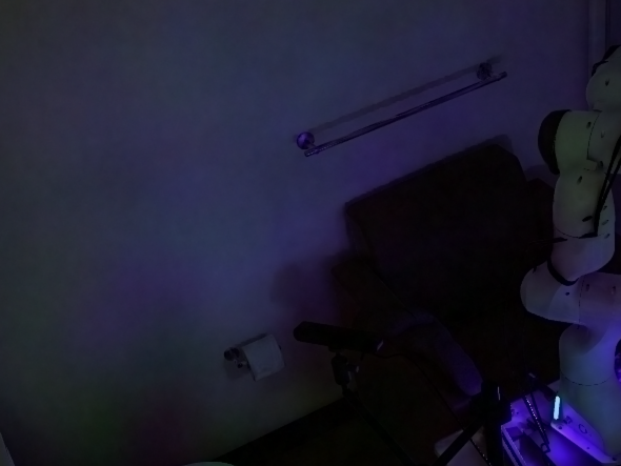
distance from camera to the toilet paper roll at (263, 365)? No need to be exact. about 9 feet
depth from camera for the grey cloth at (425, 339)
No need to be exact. about 7 feet
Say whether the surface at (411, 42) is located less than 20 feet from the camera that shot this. yes
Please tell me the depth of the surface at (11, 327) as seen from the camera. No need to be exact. about 8 feet
